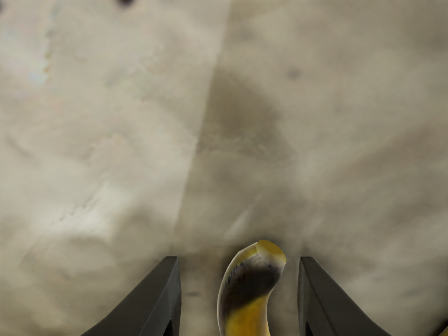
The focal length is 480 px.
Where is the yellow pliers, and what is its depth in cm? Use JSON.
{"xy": [246, 303], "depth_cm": 10.9}
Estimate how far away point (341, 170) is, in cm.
9.8
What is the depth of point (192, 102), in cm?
8.9
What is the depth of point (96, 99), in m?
0.089
